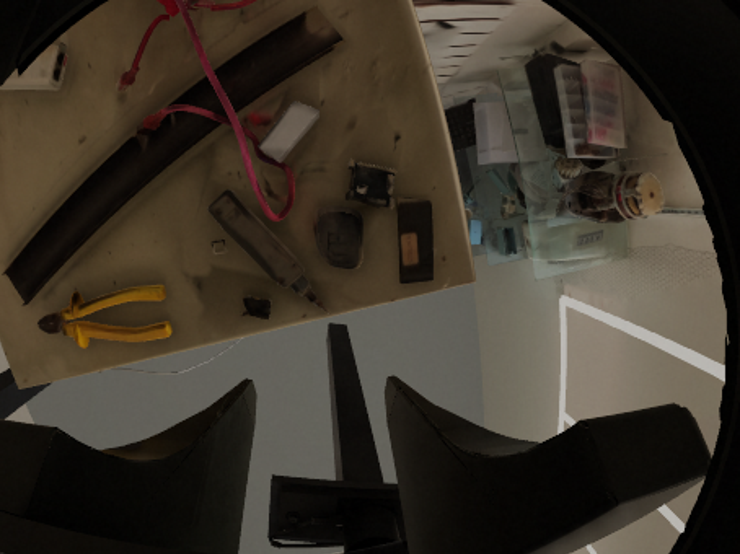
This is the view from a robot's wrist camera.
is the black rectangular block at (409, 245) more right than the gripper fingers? Yes
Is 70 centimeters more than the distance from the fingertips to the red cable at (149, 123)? Yes
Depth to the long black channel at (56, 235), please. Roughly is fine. 36 centimeters
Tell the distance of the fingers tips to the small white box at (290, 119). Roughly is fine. 26 centimeters
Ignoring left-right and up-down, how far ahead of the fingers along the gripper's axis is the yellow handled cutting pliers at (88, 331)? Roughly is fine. 16 centimeters
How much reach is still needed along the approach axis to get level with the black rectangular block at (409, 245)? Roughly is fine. 21 centimeters
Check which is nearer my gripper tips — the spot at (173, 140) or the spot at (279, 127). The spot at (279, 127)
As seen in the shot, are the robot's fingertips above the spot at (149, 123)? No
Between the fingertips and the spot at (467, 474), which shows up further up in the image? The fingertips
